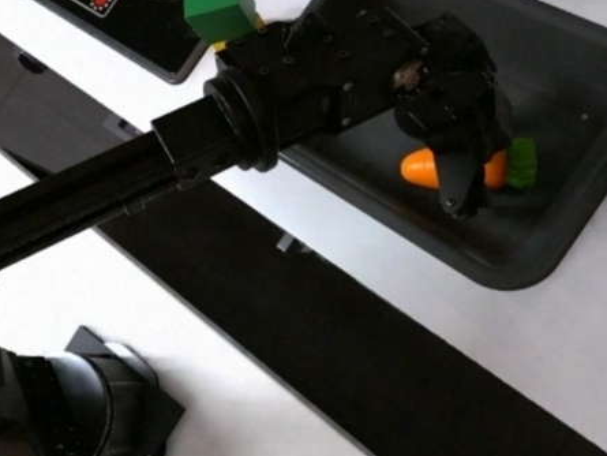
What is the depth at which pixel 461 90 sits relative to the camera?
0.31m

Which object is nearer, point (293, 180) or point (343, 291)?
point (293, 180)

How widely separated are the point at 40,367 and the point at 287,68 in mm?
345

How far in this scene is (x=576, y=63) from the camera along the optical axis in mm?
419

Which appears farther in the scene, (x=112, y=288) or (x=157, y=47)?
(x=112, y=288)

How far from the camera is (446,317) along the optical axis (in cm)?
38.3

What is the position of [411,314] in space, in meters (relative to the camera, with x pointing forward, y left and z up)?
(0.389, -0.067, -0.054)

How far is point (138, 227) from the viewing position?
1.09 m

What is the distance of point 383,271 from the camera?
40.0 centimetres

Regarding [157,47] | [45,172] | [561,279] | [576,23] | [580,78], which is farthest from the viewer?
[45,172]

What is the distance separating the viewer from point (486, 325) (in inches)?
14.82

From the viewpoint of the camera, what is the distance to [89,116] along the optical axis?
46.42 inches

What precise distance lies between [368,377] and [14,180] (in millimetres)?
574

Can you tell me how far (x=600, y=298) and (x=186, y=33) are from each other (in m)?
0.35

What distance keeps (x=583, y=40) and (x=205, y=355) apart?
0.38 meters

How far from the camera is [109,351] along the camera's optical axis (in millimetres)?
559

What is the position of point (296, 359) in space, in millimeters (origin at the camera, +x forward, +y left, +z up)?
(964, 12, -207)
